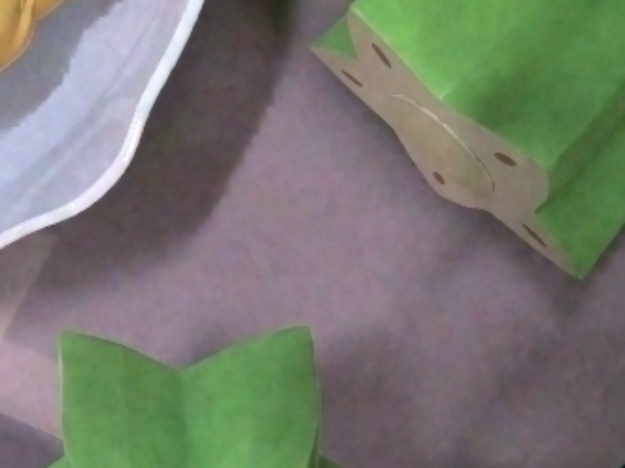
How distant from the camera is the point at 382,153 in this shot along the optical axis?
173mm

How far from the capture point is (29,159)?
0.14 m

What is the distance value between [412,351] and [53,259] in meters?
0.06

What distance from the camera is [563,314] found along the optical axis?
0.619 ft

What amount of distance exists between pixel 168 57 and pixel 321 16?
41mm

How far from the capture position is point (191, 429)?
0.418ft

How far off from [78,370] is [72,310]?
4.8 centimetres

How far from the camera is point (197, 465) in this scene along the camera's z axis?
0.403 feet

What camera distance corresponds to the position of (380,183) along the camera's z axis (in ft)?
0.57

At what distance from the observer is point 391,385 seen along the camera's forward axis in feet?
0.62

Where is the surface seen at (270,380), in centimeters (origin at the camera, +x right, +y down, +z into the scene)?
(-0.5, 1.6, 13.0)

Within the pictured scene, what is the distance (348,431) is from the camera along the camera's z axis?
0.19 meters

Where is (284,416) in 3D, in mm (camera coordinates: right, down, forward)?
(-3, 20, 124)

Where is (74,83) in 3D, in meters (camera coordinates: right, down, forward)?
(-0.031, -0.019, 0.147)

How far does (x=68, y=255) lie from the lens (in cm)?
17.0
